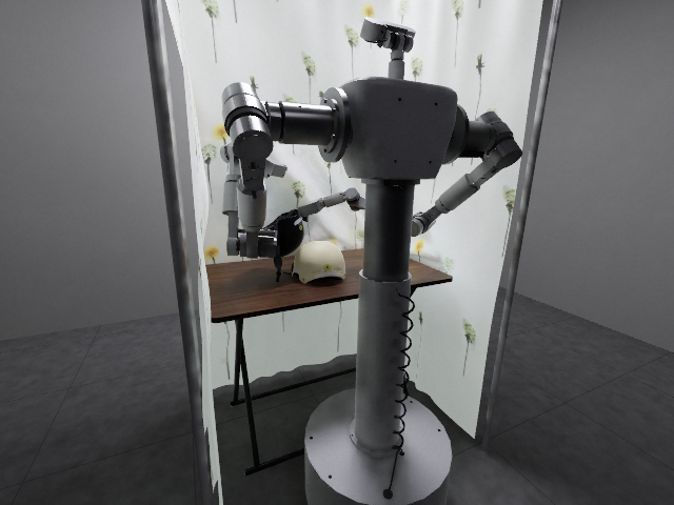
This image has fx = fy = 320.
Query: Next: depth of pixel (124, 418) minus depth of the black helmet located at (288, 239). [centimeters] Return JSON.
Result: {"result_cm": 30}
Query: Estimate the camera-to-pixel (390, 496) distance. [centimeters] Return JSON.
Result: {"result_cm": 92}
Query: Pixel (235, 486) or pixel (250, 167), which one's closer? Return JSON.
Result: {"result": "pixel (250, 167)"}
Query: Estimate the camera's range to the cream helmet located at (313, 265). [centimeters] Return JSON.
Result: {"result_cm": 126}
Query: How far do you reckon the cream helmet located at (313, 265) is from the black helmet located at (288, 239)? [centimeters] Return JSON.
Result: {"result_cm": 14}
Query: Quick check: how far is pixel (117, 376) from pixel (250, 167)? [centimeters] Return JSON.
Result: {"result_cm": 182}
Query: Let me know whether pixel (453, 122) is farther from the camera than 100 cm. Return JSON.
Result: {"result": false}
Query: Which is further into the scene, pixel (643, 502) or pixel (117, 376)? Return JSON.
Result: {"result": "pixel (117, 376)"}
